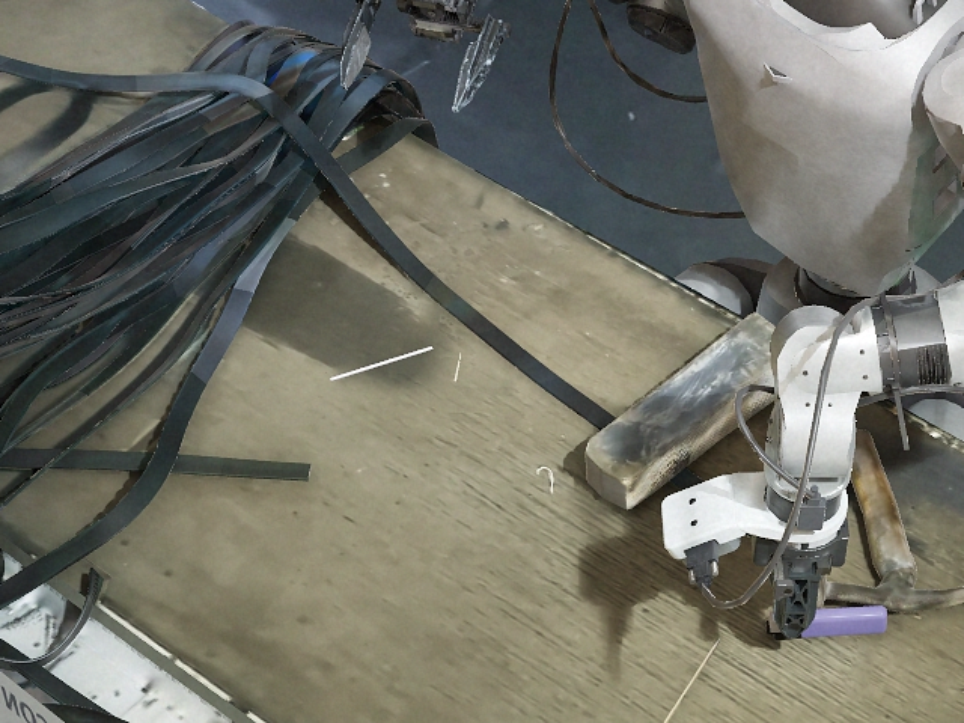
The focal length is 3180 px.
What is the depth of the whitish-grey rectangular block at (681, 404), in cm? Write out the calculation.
Actual span ~ 5.8 cm
Edges: (664, 382), (713, 445)
Apparent span = sqrt((713 - 664)**2 + (445 - 382)**2) = 80 px
Depth = focal length * actual span / apparent span = 3180 * 5.8 / 80 = 230.6 cm
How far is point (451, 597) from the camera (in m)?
2.251
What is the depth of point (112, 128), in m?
2.583
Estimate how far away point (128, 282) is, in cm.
247.2
